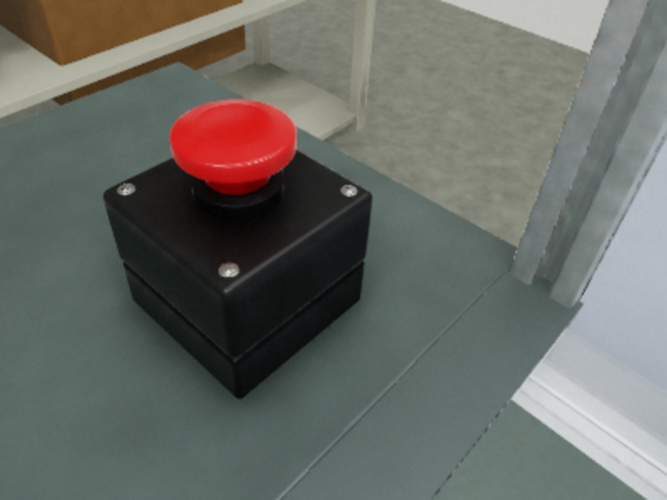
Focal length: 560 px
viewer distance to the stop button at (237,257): 171 mm.
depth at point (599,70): 183 mm.
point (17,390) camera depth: 200 mm.
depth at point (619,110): 194 mm.
